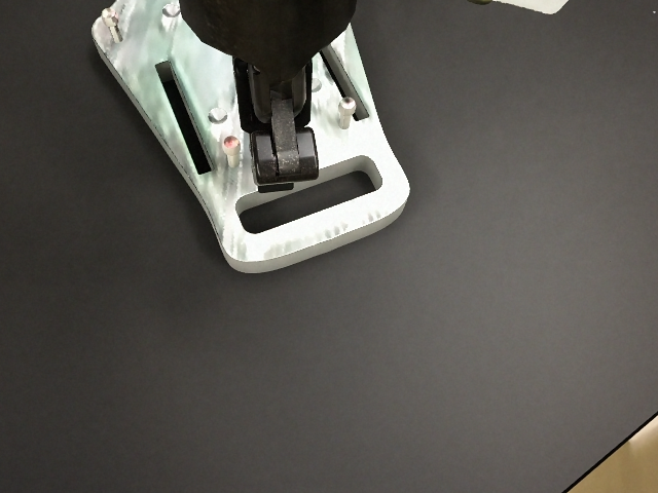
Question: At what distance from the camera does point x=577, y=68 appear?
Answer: ~46.9cm

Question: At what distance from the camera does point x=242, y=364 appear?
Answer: ~36.4cm

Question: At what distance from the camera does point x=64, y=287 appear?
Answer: ~37.5cm

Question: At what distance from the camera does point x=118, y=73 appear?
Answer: ~41.6cm

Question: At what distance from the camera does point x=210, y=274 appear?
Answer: ~38.5cm

